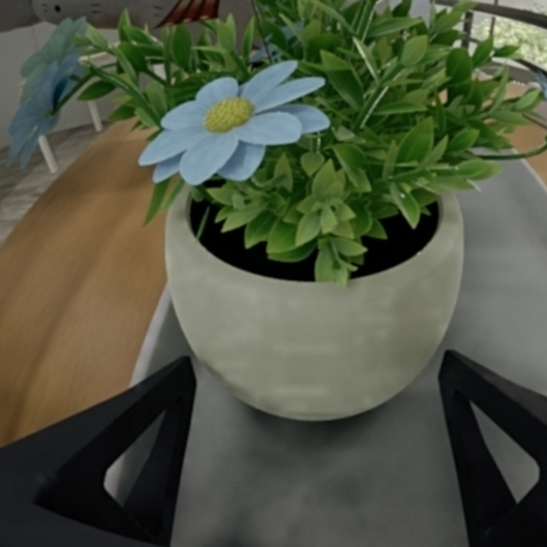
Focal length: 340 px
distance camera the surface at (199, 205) 12.5 cm
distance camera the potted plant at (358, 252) 8.2 cm
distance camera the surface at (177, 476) 9.5 cm
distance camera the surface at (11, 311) 20.0 cm
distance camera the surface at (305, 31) 6.7 cm
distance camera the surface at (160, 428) 10.0 cm
